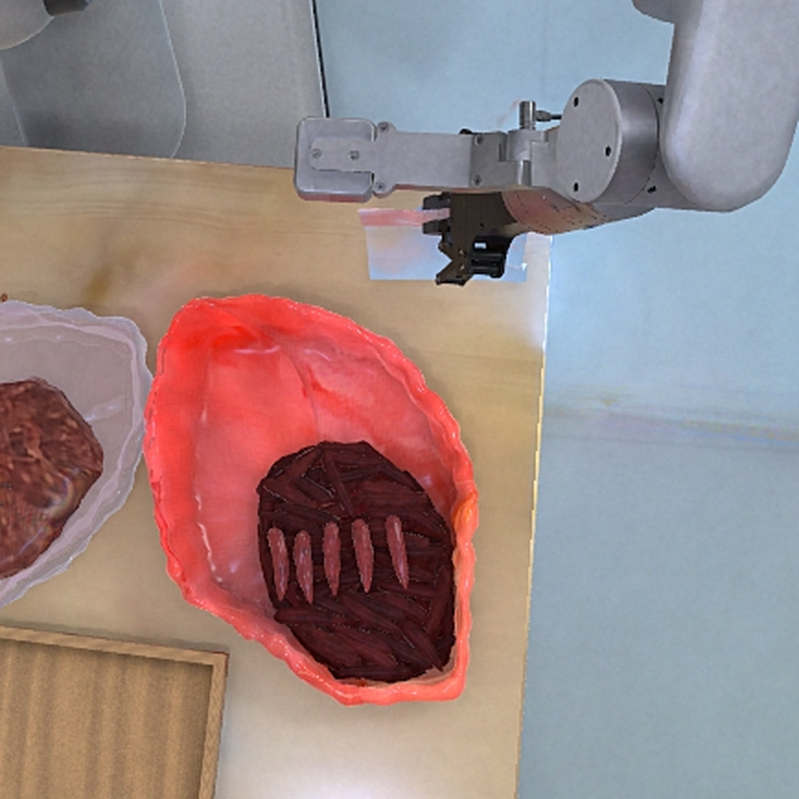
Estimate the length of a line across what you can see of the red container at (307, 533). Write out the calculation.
Real size ≈ 25.7 cm
Edge pixels: (299, 677), (320, 307)
Apparent size = √((320 − 299)² + (677 − 307)²) = 371 px
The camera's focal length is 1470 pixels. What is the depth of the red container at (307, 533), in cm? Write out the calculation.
Distance = focal length × real size / apparent size = 1470 × 25.7 / 371 = 101.8 cm
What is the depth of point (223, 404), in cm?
111.0
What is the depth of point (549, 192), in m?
0.751
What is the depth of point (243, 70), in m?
1.657
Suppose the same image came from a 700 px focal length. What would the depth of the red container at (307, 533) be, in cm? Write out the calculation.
Distance = focal length × real size / apparent size = 700 × 25.7 / 371 = 48.5 cm
